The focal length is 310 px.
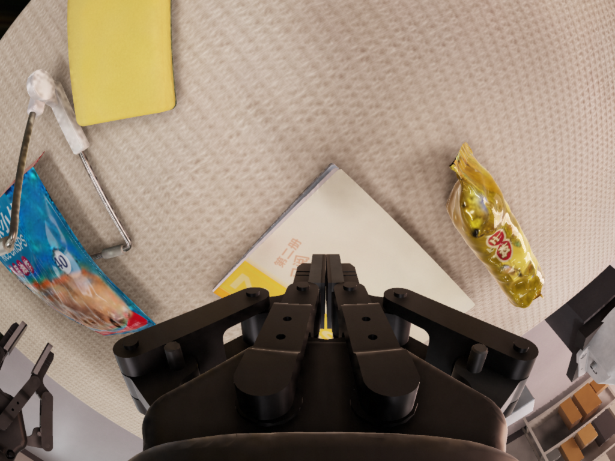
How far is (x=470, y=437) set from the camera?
4.6 cm

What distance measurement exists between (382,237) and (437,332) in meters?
0.147

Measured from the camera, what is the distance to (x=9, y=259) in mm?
197

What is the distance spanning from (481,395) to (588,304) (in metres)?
0.601

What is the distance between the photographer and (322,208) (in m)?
0.218

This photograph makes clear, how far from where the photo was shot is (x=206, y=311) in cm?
9.8

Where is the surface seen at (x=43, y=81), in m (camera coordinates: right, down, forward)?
(-0.184, -0.104, 0.143)

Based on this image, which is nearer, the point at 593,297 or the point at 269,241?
the point at 269,241

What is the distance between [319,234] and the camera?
22.9 cm

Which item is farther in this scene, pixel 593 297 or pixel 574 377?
pixel 574 377

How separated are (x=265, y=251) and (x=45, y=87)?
210 mm

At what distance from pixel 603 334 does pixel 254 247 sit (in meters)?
0.612

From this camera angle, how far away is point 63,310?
0.228 metres

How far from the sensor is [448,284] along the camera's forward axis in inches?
10.37

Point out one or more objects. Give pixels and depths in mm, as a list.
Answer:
- blue snack bag [81, 295]: 215 mm
- silver wire stand [53, 95]: 155 mm
- yellow sponge [116, 51]: 144 mm
- gold biscuit bag [476, 192]: 175 mm

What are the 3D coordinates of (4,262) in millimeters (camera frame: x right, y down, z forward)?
(-299, 32, 201)

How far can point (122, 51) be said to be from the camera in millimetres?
145

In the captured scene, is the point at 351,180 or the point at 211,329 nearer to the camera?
the point at 211,329
